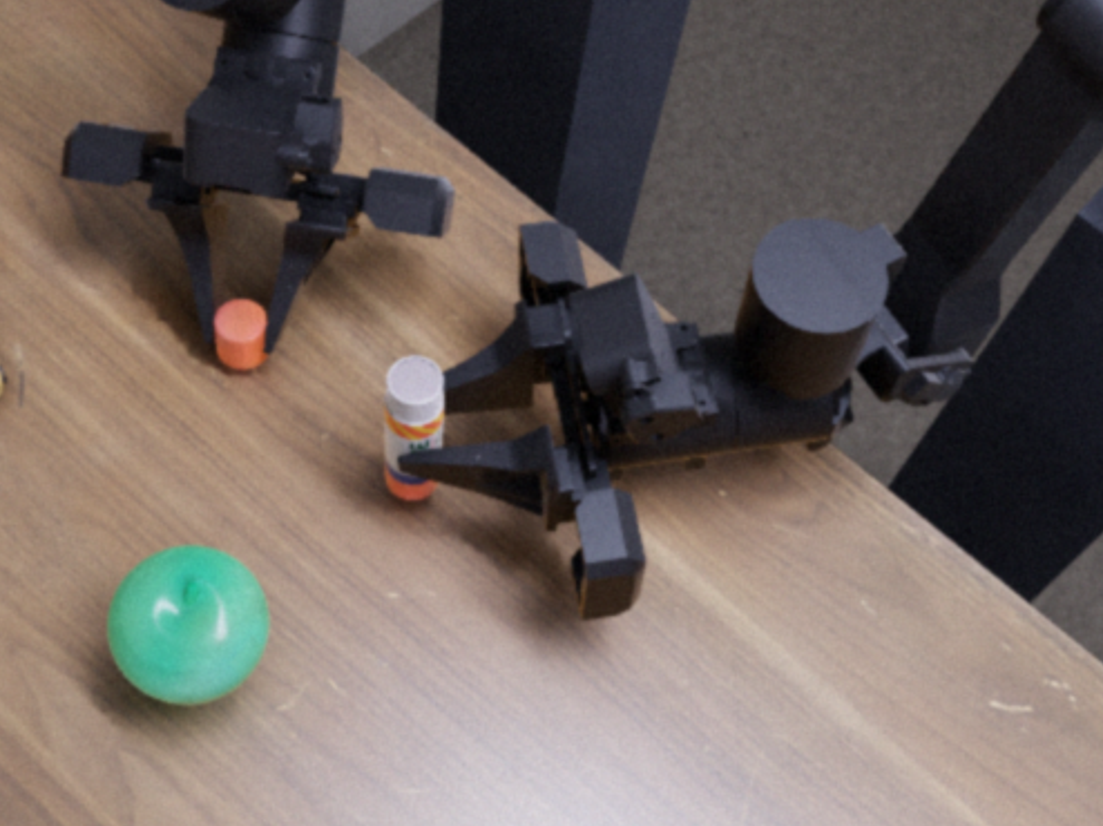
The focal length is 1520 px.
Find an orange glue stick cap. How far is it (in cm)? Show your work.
Pixel: (233, 327)
Endpoints: (241, 299), (241, 367)
Span in the image = 367 - 299 = 68 px
Physical span: about 3.5 cm
Depth = focal length * physical span / span in the image = 1520 * 3.5 / 68 = 78.2 cm
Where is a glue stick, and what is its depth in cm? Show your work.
Pixel: (420, 376)
Endpoints: (384, 428), (442, 428)
Span in the image = 442 - 384 = 58 px
Physical span: about 2.6 cm
Depth = focal length * physical span / span in the image = 1520 * 2.6 / 58 = 68.1 cm
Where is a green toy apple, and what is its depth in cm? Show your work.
Pixel: (186, 615)
Endpoints: (131, 680), (245, 567)
Span in the image = sqrt((245 - 131)^2 + (680 - 567)^2) = 161 px
Physical span: about 6.8 cm
Depth = focal length * physical span / span in the image = 1520 * 6.8 / 161 = 64.2 cm
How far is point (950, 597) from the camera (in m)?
0.767
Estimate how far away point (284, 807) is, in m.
0.689
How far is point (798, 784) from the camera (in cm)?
71.5
